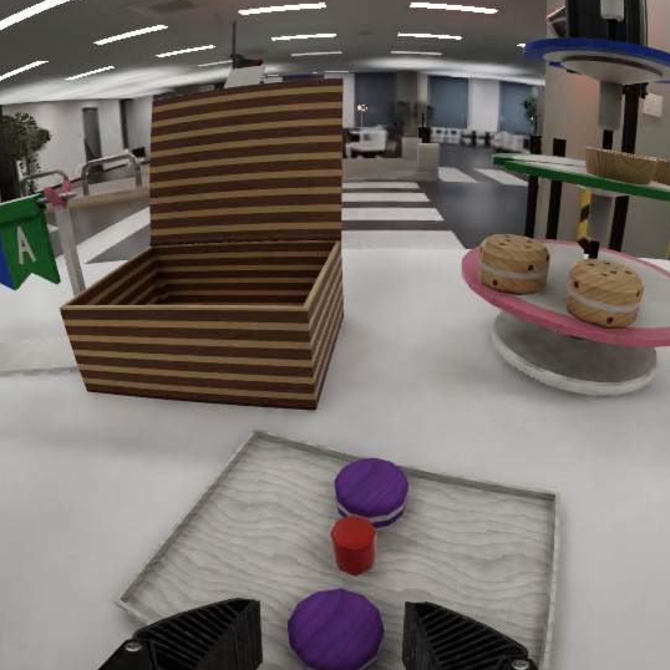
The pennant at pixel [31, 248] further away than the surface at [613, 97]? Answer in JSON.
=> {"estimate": true}
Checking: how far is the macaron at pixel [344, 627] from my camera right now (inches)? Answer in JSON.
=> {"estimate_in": 5.5}
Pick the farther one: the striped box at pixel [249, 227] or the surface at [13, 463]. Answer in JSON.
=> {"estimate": "striped box at pixel [249, 227]"}
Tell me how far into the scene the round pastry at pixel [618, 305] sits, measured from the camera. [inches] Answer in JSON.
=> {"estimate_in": 9.1}
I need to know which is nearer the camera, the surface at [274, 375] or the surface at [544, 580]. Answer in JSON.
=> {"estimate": "surface at [544, 580]"}
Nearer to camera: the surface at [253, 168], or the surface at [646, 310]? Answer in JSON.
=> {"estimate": "surface at [646, 310]"}
